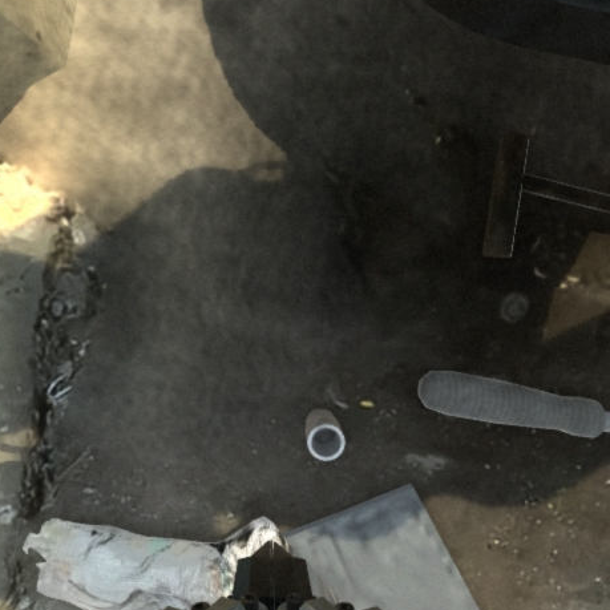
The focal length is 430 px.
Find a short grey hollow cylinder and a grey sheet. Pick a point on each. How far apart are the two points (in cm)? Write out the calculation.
Short grey hollow cylinder: pixel (328, 444), depth ≈ 32.4 cm
Grey sheet: pixel (415, 566), depth ≈ 34.4 cm
Gap across the image ≈ 12.7 cm
Depth gap = 34.4 - 32.4 = 2.0 cm
Distance = √(gap across the image² + depth gap²) = √(12.7² + 2.0²) = 12.9 cm
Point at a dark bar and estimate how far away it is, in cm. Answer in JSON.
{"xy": [507, 180], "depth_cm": 30.4}
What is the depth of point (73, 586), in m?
0.332
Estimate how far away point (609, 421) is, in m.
0.313
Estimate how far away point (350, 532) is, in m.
0.342
